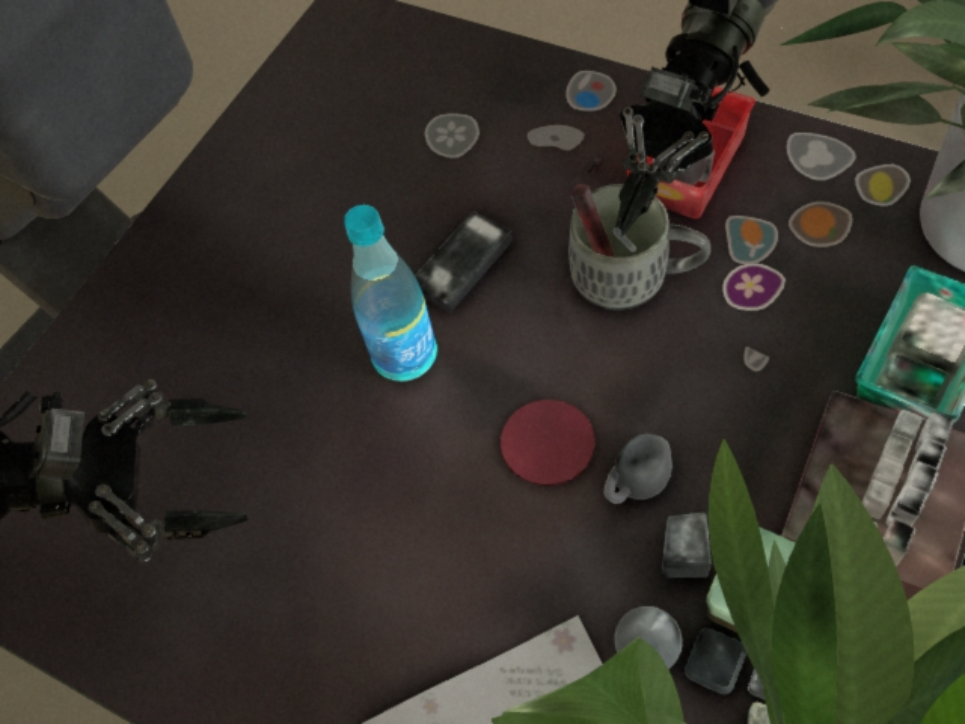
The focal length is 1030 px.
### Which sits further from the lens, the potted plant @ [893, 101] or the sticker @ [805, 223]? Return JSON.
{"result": "sticker"}

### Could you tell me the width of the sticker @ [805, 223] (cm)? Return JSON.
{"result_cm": 6}

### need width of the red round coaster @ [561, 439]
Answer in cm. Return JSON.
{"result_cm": 9}

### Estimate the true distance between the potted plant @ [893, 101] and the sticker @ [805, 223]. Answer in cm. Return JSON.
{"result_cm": 20}

